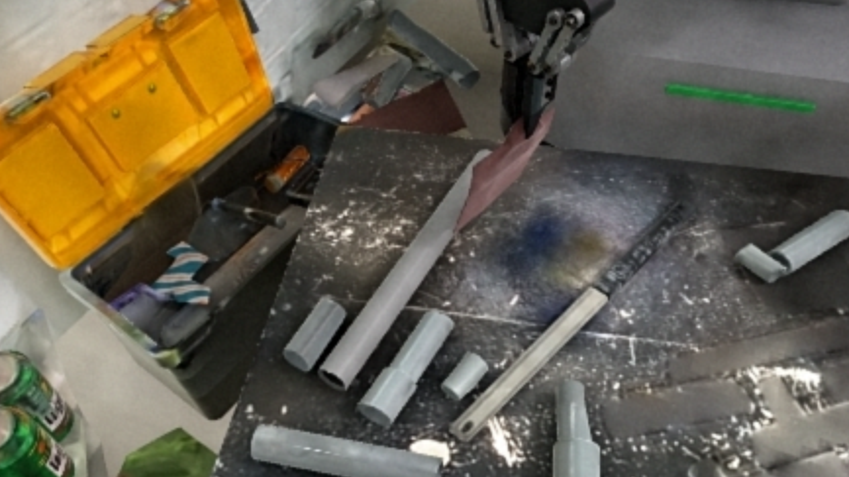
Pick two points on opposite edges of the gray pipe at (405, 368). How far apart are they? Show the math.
Physical size ≈ 10.6 cm
Opposite edges: (370, 420), (444, 314)
Apparent size = √((444 - 370)² + (420 - 314)²) = 129 px
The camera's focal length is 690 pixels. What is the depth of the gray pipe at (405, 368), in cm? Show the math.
Depth = focal length · physical size / apparent size = 690 · 10.6 / 129 = 56.7 cm
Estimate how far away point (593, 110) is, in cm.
84.4
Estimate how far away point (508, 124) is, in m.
0.97
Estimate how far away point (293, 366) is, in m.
0.58
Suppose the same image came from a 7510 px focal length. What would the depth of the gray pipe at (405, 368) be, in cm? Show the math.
Depth = focal length · physical size / apparent size = 7510 · 10.6 / 129 = 617.1 cm
